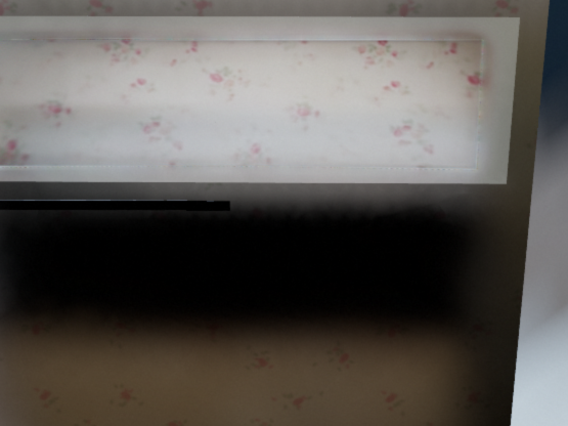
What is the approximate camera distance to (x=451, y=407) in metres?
3.83

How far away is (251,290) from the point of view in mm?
3655

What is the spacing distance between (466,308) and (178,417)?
2.383ft

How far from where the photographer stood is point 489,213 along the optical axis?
11.584 ft

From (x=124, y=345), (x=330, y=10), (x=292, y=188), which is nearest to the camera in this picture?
(x=330, y=10)

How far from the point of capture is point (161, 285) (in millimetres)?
3652

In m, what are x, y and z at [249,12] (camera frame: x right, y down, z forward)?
(-0.069, -0.396, 3.278)

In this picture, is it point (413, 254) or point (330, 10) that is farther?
point (413, 254)

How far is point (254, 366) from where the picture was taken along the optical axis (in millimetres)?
3773

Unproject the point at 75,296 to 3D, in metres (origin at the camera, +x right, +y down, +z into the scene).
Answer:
(-0.463, 0.185, 3.673)

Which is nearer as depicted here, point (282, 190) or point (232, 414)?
point (282, 190)

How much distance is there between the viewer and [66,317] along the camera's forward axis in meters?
3.71

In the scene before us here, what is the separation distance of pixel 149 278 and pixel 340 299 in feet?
1.39

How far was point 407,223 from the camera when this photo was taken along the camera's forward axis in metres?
3.55

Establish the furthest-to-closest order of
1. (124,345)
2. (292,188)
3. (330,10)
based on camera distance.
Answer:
(124,345)
(292,188)
(330,10)

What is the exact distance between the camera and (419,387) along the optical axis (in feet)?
12.46

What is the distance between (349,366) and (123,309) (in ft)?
1.74

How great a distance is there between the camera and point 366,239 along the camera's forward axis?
11.723ft

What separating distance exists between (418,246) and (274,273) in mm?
319

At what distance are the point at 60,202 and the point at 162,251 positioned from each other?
24.6 cm

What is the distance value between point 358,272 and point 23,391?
33.16 inches

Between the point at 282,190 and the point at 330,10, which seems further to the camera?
the point at 282,190

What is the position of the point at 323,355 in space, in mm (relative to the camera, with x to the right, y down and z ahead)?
(90, 323, 3753)
